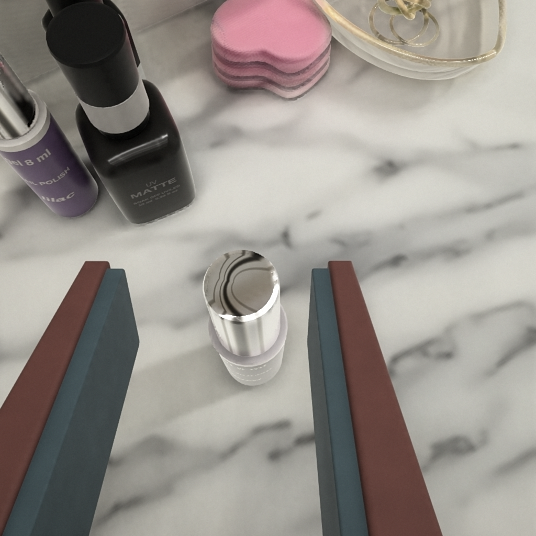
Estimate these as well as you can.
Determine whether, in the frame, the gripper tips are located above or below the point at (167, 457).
Above
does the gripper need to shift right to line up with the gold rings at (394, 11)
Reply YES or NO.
YES
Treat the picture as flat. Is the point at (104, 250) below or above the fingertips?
Above
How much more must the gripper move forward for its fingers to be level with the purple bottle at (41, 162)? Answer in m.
0.074 metres
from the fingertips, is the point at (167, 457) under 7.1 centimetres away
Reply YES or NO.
NO
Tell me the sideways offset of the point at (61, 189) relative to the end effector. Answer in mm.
Left 61 millimetres
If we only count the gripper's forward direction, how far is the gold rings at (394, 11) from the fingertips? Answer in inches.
6.3 inches
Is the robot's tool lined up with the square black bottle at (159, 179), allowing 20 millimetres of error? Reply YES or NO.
NO
